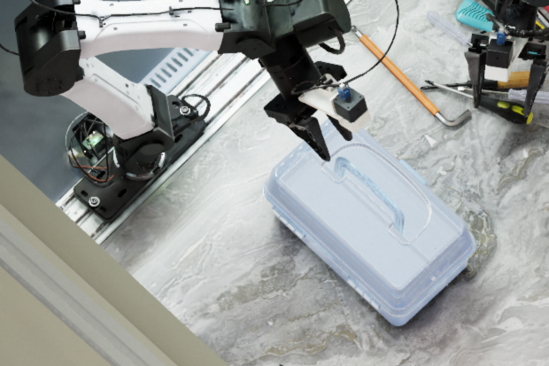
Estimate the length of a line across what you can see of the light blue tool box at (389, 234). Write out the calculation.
True size ≈ 27.0 cm
Edges: (295, 147), (445, 286)
Size in the image = √((445 - 295)² + (286 - 147)²) = 205 px
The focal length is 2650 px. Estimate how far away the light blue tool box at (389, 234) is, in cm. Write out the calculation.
Distance from the camera = focal length · true size / size in the image = 2650 · 27.0 / 205 = 349.0 cm
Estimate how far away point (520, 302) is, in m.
3.58
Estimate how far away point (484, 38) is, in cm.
353.5
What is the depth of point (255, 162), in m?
3.65
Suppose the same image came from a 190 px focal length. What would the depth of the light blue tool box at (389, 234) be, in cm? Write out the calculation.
Distance from the camera = focal length · true size / size in the image = 190 · 27.0 / 205 = 25.0 cm
